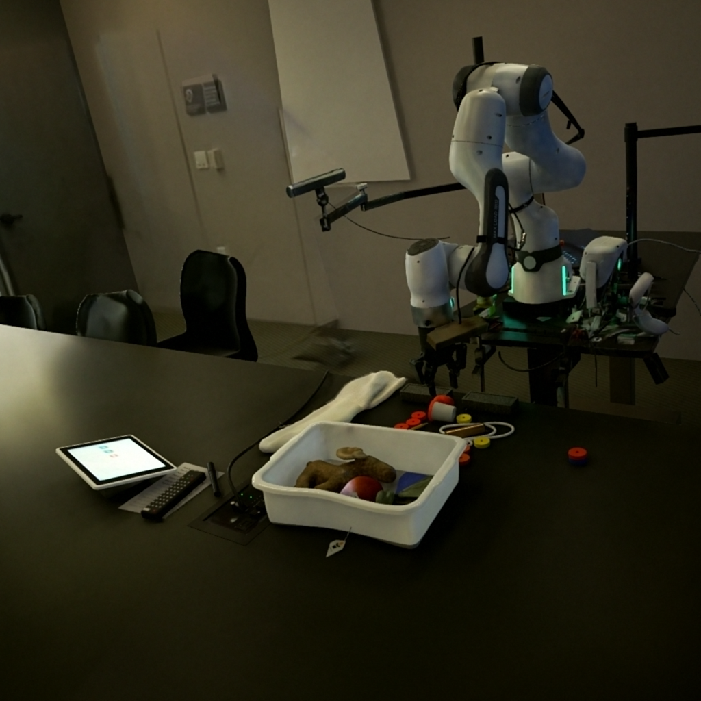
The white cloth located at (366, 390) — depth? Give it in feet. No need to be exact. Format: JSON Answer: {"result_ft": 6}
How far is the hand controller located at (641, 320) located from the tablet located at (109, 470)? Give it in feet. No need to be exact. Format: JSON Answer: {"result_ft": 4}
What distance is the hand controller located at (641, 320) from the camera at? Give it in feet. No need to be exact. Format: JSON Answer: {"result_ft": 5}
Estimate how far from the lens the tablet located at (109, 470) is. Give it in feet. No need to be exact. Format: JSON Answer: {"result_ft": 5}
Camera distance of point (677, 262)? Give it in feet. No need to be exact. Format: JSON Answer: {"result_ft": 7}
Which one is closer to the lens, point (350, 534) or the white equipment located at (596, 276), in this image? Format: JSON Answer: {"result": "point (350, 534)"}
